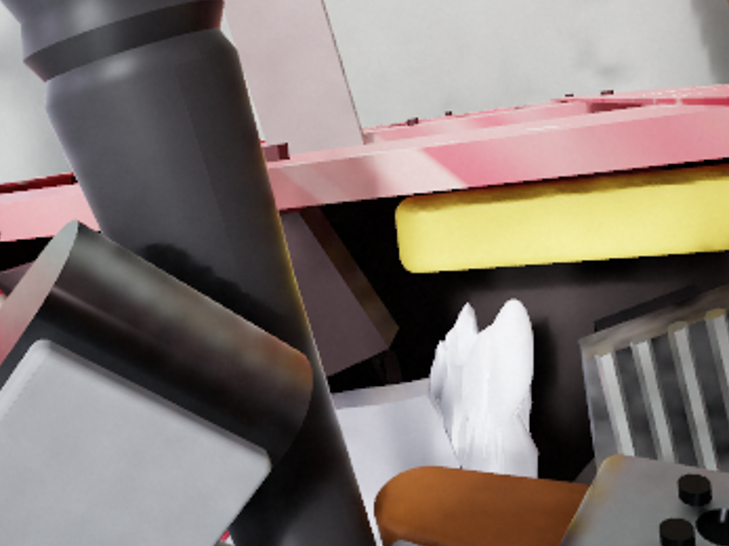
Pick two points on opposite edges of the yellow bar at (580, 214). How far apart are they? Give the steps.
Physical span ≈ 1.7 cm
Opposite edges: (578, 178), (584, 260)
Span in the image = √((584 − 578)² + (260 − 178)²) = 82 px
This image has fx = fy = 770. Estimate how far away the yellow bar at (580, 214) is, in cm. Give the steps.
Distance = focal length × physical span / span in the image = 770 × 1.7 / 82 = 16.0 cm
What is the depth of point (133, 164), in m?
0.086
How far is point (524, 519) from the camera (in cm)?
10.7
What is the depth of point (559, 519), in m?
0.105
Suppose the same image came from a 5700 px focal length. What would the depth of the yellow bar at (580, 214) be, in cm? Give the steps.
Distance = focal length × physical span / span in the image = 5700 × 1.7 / 82 = 118.2 cm
